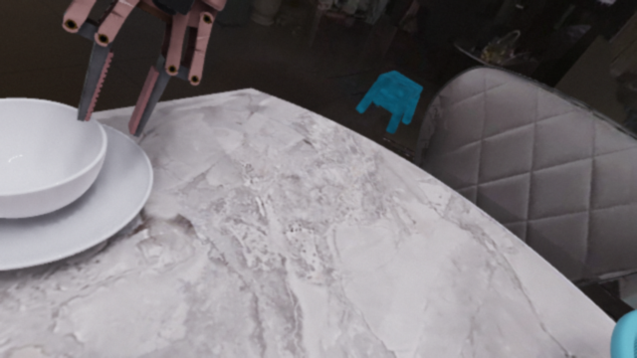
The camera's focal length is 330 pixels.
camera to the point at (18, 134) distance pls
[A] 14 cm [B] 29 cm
B
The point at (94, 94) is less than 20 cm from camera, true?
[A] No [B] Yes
A
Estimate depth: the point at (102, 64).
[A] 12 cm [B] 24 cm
B
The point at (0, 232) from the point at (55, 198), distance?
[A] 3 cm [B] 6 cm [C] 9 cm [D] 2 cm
B
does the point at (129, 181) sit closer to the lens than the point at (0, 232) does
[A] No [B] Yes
A
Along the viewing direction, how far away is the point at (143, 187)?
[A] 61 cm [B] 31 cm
B
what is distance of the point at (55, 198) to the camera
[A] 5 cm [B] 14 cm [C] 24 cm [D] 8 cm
C
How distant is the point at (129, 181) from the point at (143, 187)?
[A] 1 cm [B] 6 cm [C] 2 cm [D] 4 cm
C
